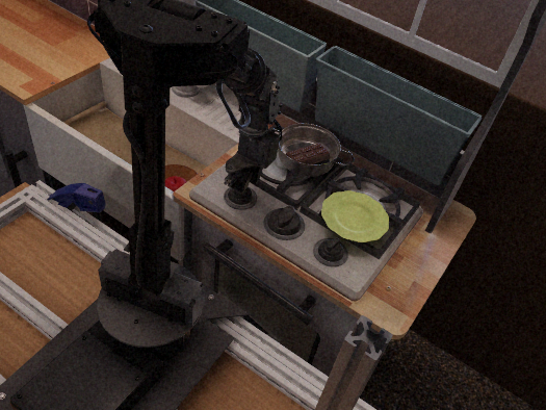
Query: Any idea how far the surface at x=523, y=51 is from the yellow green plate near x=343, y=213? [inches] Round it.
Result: roughly 12 inches
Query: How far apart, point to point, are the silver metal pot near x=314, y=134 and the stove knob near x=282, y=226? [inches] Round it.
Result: roughly 8 inches
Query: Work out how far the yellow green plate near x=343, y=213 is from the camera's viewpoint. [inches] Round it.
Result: roughly 31 inches
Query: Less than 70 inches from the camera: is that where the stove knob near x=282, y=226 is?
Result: yes
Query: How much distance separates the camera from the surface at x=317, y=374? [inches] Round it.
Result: roughly 24 inches
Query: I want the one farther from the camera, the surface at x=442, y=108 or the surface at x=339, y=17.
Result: the surface at x=339, y=17
